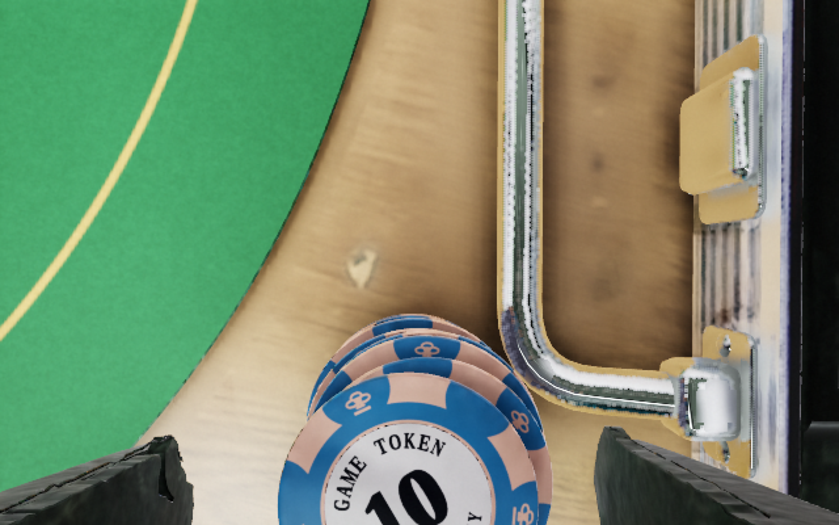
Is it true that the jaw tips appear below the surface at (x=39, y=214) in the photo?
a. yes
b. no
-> a.
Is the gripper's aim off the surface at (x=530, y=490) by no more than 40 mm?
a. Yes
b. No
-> a.
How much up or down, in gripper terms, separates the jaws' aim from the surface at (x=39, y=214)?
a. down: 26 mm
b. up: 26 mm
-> b.
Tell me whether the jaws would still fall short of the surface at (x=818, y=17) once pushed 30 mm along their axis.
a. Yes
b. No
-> a.
